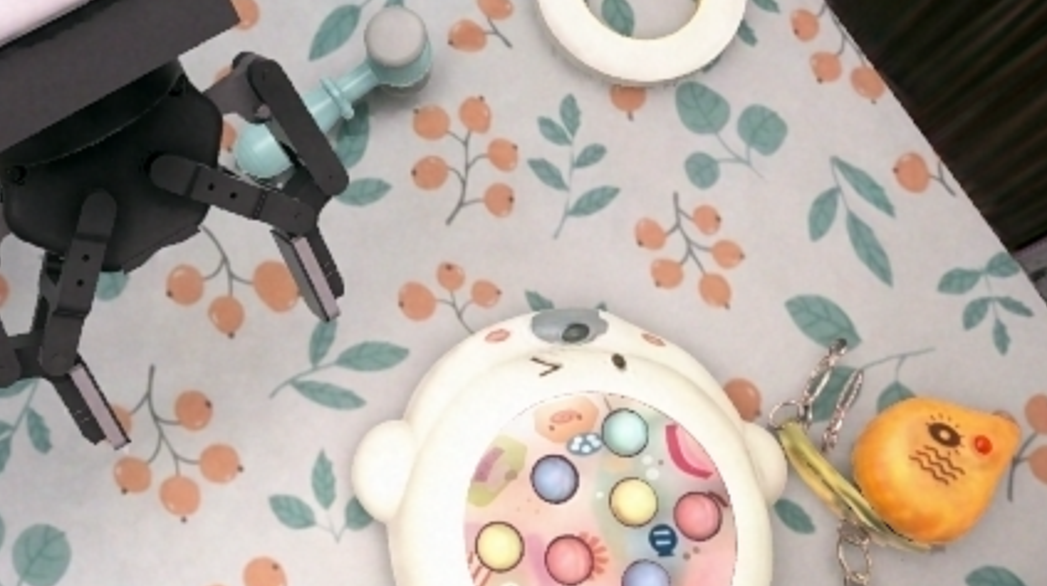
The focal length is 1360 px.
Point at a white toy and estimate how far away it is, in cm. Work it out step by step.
Location: (553, 520)
Opposite edges: (354, 484), (784, 484)
Size in the image = 784 − 354 = 430 px
Actual size ≈ 22.8 cm
Depth = focal length × actual size / size in the image = 1360 × 22.8 / 430 = 72.1 cm
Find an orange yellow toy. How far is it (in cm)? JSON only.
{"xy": [907, 480], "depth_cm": 71.6}
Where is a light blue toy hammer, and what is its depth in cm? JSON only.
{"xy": [389, 60], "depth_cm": 72.6}
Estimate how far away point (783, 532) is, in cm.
73.5
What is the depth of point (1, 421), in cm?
71.5
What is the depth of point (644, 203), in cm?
79.0
